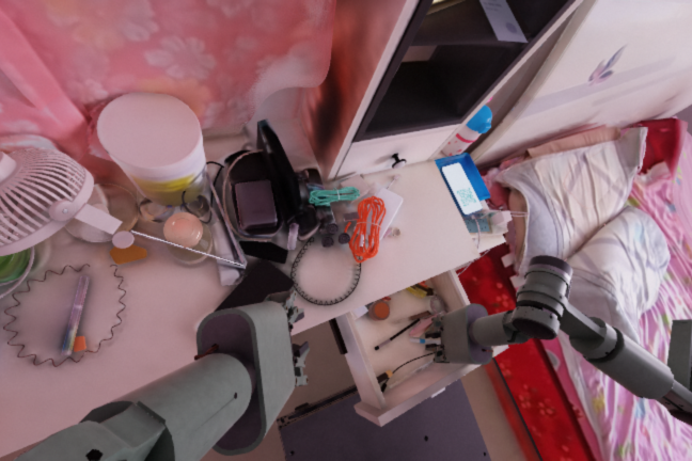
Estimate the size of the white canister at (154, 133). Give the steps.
Physical size: about 12.1 cm
Endpoints: (150, 182), (158, 94)
Apparent size = sqrt((158 - 150)^2 + (182 - 94)^2) = 88 px
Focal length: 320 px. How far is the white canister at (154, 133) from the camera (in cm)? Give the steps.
Distance = focal length * physical size / apparent size = 320 * 12.1 / 88 = 44.0 cm
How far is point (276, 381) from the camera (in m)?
0.260
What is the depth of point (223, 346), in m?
0.234
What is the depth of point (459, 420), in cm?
93.2
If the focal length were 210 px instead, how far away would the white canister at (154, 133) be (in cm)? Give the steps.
Distance = focal length * physical size / apparent size = 210 * 12.1 / 88 = 28.9 cm
